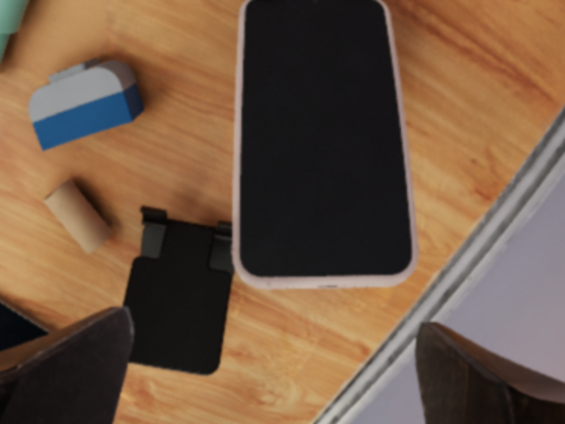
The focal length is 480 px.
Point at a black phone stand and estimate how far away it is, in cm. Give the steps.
Pixel: (173, 306)
Edge pixels: (127, 283), (229, 299)
Span in the image = sqrt((229 - 127)**2 + (299 - 283)**2) = 103 px
Physical span ~ 6.4 cm
Distance from the camera = focal length * physical span / span in the image = 480 * 6.4 / 103 = 29.8 cm
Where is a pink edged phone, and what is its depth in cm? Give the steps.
Pixel: (322, 136)
Edge pixels: (234, 141), (408, 141)
Span in the image = 408 - 234 = 174 px
Physical span ~ 7.4 cm
Distance from the camera = focal length * physical span / span in the image = 480 * 7.4 / 174 = 20.4 cm
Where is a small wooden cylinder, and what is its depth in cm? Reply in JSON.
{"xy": [66, 210], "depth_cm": 29.5}
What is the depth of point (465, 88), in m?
0.291
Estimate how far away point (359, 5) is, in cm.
21.0
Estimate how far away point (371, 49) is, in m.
0.205
